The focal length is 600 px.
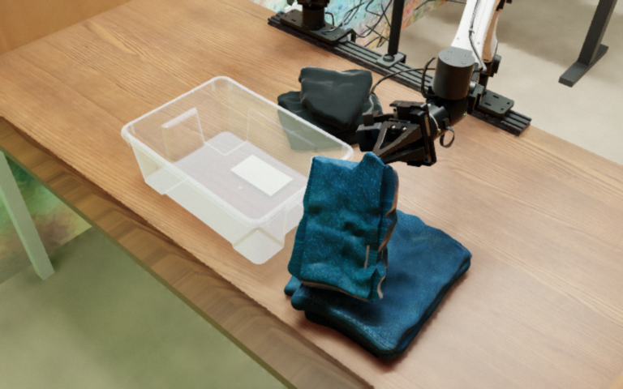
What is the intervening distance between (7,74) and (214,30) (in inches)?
22.01

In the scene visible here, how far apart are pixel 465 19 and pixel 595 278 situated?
0.526 m

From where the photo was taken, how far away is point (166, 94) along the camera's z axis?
1.502 meters

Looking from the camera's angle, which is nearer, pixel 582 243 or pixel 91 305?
pixel 582 243

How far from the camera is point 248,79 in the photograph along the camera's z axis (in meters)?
1.556

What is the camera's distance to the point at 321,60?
64.24 inches

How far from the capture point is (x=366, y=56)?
5.297ft

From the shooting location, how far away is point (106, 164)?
1.306 metres

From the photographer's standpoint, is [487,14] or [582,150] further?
[582,150]

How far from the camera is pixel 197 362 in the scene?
181.3 centimetres

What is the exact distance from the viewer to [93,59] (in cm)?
161.2

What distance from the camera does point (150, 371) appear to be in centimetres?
178.9

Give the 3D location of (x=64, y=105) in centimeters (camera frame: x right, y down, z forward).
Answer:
(-59.6, -21.4, 145.9)

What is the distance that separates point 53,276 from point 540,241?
1583mm

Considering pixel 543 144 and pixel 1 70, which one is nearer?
pixel 543 144

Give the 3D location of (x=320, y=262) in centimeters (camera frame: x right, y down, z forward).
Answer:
(1.3, 10.8, 95.3)

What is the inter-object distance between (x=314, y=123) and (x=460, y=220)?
1.239 ft
